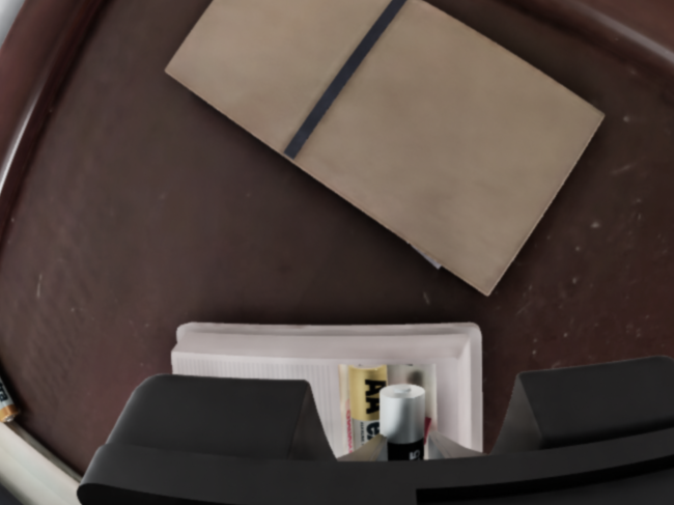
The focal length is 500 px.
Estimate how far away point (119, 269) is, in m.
0.21
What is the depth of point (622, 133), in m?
0.19
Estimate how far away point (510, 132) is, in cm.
17.6
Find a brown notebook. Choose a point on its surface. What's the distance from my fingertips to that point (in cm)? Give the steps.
Where the fingertips would meet: pixel (406, 442), depth ≈ 14.8 cm
Brown notebook: pixel (271, 55), depth ≈ 18.9 cm
Forward = object depth − fingertip depth = 18.9 − 14.8 = 4.1 cm
Right of the fingertips ≈ -5.2 cm
Down from the fingertips ≈ -13.5 cm
Straight-line distance = √(forward² + right² + down²) = √(4.1² + (-5.2)² + (-13.5)²) = 15.0 cm
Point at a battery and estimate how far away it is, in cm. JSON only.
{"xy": [8, 409], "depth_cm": 20.9}
